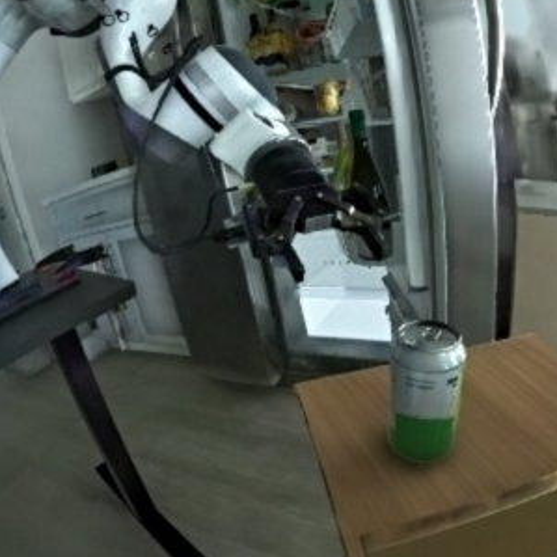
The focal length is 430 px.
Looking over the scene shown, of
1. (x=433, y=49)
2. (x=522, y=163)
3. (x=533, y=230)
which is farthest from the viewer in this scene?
(x=522, y=163)

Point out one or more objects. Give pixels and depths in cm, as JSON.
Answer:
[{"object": "wooden stool", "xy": [477, 524], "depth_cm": 15.8}, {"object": "green white can", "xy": [436, 358], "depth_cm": 31.5}]

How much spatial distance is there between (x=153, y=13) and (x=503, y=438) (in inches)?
26.85

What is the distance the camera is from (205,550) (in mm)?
919

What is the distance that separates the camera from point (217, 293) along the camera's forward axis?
58.10 inches

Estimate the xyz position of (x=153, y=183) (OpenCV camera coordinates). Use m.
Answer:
(-0.429, -0.348, 1.457)

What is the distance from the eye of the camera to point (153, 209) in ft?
4.964

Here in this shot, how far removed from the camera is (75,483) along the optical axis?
1.254m

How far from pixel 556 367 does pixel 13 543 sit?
4.952 feet

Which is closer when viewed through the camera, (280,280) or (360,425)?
(360,425)

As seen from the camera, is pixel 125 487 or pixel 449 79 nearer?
pixel 449 79

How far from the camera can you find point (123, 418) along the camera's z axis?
5.249 feet

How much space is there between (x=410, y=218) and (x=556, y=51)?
4.107ft

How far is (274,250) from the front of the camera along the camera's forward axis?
1.391 feet

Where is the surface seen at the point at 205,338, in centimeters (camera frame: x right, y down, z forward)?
(-27.5, 22.0, 160.0)

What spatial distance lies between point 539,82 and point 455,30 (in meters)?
1.096

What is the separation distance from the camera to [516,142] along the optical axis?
4.797 ft

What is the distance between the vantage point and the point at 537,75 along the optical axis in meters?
1.325
